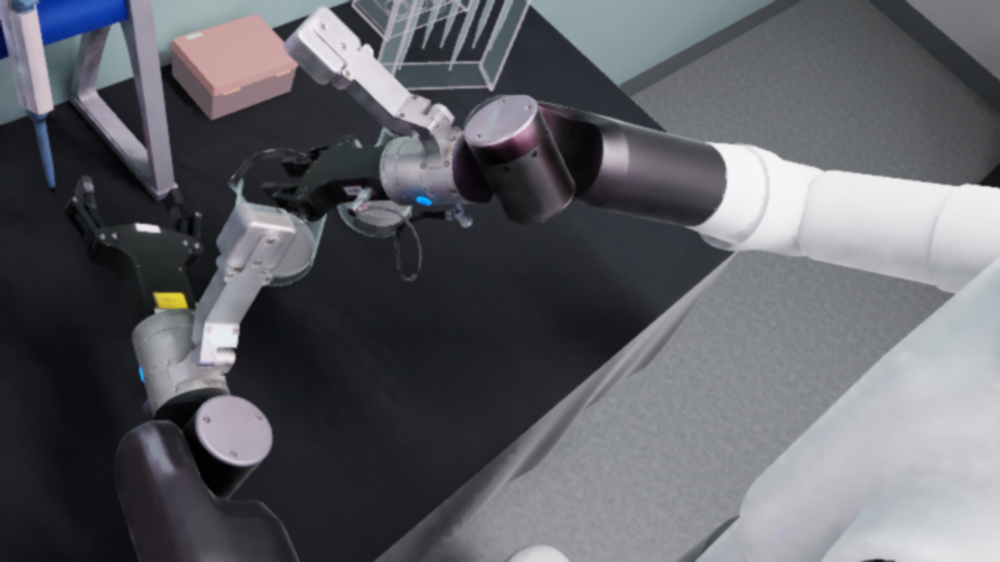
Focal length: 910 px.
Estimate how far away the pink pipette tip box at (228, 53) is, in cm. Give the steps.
True size ~ 9.8 cm
Opposite edges: (218, 24), (248, 106)
Apparent size = sqrt((248 - 218)**2 + (106 - 24)**2) = 87 px
Distance = focal length * true size / apparent size = 910 * 9.8 / 87 = 102.5 cm
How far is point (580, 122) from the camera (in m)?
0.72
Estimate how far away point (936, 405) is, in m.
0.43
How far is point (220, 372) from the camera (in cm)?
67.5
